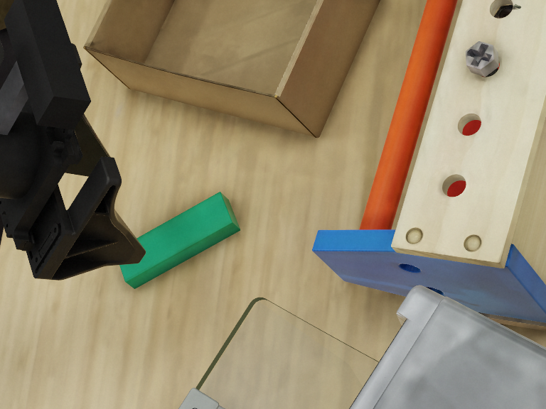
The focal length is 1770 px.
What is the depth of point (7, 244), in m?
1.348
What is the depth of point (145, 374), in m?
1.245
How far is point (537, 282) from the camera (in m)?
1.073
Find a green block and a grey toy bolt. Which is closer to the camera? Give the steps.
Green block: at (171, 245), depth: about 126.1 cm
Grey toy bolt: at (486, 57), depth: about 107.5 cm
Depths: 107.5 < 126.1
Closer: grey toy bolt
